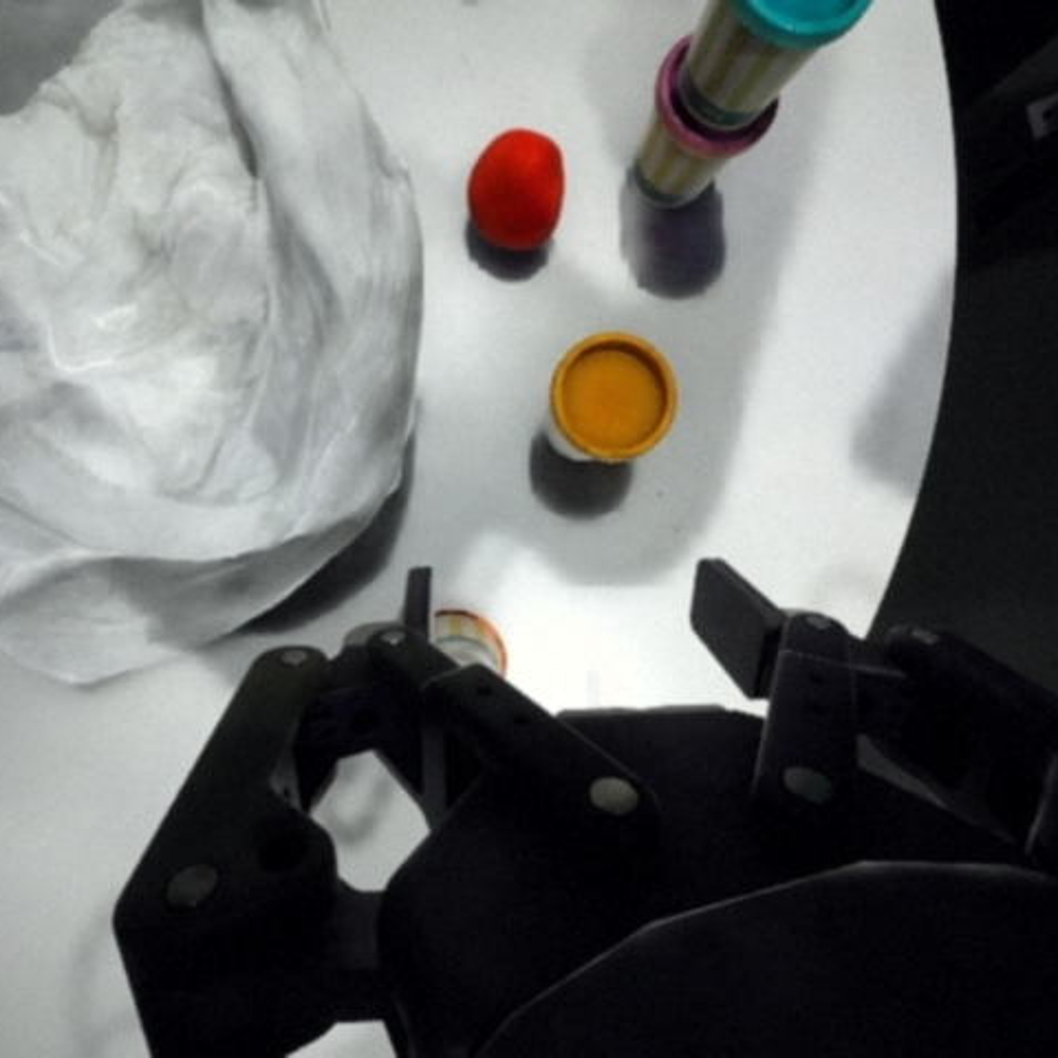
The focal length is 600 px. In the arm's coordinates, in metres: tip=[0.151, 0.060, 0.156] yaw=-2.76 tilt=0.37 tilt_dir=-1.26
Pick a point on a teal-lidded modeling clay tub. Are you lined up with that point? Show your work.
Teal-lidded modeling clay tub: pixel (710, 78)
Going straight down, the gripper lands at: (510, 564)
Offset right in the picture ≈ 0.068 m
Offset up in the picture ≈ 0.180 m
Picture right, in the arm's axes = (cos(yaw), sin(yaw)) = (cos(-2.76), sin(-2.76)) = (-0.928, -0.372)
Picture up, in the arm's axes = (-sin(yaw), cos(yaw)) = (0.372, -0.928)
Move = offset right * picture right + offset up * picture up = 0.068 * (-0.928, -0.372) + 0.180 * (0.372, -0.928) = (0.004, -0.192) m
New position = tip + move = (0.151, 0.060) + (0.004, -0.192) = (0.155, -0.132) m
Length of the move = sqrt(0.004^2 + (-0.192)^2) = 0.192 m
Lined up (within 0.02 m)? 0.192 >= 0.02, so no
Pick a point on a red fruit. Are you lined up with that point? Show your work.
Red fruit: pixel (503, 170)
Going straight down, the gripper lands at: (510, 564)
Offset right in the picture ≈ -0.005 m
Offset up in the picture ≈ 0.164 m
Picture right, in the arm's axes = (cos(yaw), sin(yaw)) = (cos(-2.76), sin(-2.76)) = (-0.928, -0.372)
Picture up, in the arm's axes = (-sin(yaw), cos(yaw)) = (0.372, -0.928)
Move = offset right * picture right + offset up * picture up = -0.005 * (-0.928, -0.372) + 0.164 * (0.372, -0.928) = (0.066, -0.150) m
New position = tip + move = (0.151, 0.060) + (0.066, -0.150) = (0.217, -0.090) m
Length of the move = sqrt(0.066^2 + (-0.150)^2) = 0.164 m
Lined up (within 0.02 m)? 0.164 >= 0.02, so no
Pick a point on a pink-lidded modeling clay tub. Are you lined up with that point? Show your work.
Pink-lidded modeling clay tub: pixel (655, 157)
Going straight down, the gripper lands at: (510, 564)
Offset right in the picture ≈ 0.065 m
Offset up in the picture ≈ 0.181 m
Picture right, in the arm's axes = (cos(yaw), sin(yaw)) = (cos(-2.76), sin(-2.76)) = (-0.928, -0.372)
Picture up, in the arm's axes = (-sin(yaw), cos(yaw)) = (0.372, -0.928)
Move = offset right * picture right + offset up * picture up = 0.065 * (-0.928, -0.372) + 0.181 * (0.372, -0.928) = (0.007, -0.192) m
New position = tip + move = (0.151, 0.060) + (0.007, -0.192) = (0.158, -0.132) m
Length of the move = sqrt(0.007^2 + (-0.192)^2) = 0.192 m
Lined up (within 0.02 m)? 0.192 >= 0.02, so no
